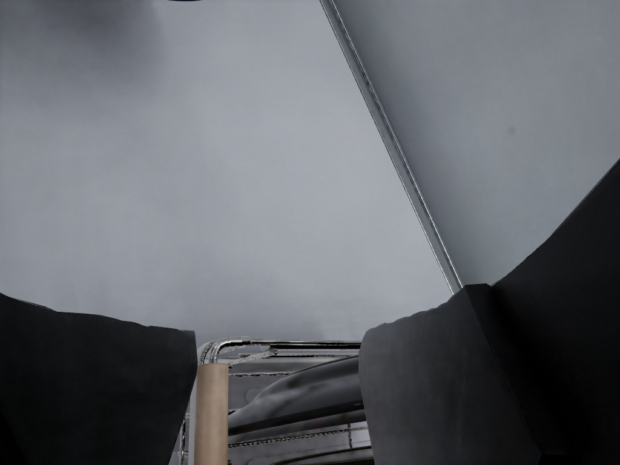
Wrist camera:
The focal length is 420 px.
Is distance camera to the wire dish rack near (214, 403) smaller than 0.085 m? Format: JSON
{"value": false}
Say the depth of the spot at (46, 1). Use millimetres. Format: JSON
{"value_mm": 405}
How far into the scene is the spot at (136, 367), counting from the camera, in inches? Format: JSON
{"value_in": 2.7}
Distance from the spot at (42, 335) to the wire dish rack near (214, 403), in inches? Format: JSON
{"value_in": 6.1}
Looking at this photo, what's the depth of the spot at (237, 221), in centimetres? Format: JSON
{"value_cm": 45.3}
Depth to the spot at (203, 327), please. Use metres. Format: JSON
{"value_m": 0.394}
